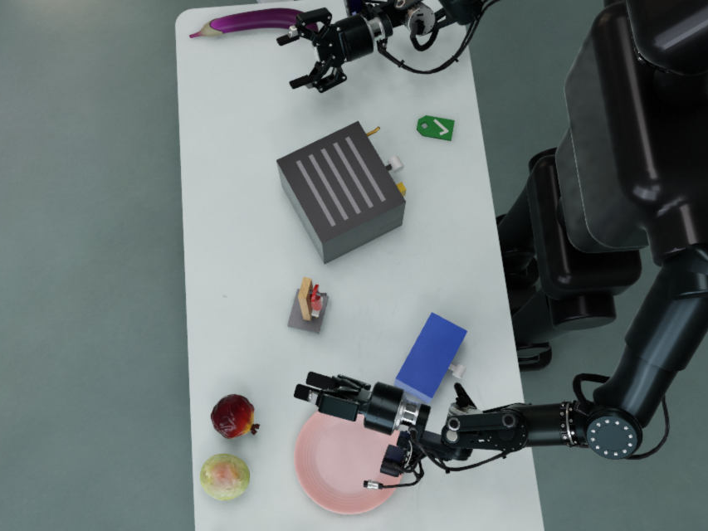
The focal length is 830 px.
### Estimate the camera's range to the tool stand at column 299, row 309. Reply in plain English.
The distance from the camera to the tool stand at column 299, row 309 is 1.53 m.

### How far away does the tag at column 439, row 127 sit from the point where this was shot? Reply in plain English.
The tag at column 439, row 127 lies at roughly 1.64 m from the camera.

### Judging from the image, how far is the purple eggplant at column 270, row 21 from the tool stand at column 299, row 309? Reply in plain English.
Between the purple eggplant at column 270, row 21 and the tool stand at column 299, row 309, the distance is 0.60 m.

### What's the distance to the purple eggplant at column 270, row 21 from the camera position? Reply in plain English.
The z-distance from the camera to the purple eggplant at column 270, row 21 is 1.67 m.

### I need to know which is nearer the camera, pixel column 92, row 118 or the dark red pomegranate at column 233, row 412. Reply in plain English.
In the comparison between pixel column 92, row 118 and the dark red pomegranate at column 233, row 412, the closer to the camera is the dark red pomegranate at column 233, row 412.

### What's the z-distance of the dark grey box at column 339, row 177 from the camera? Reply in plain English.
The photo places the dark grey box at column 339, row 177 at a depth of 1.48 m.

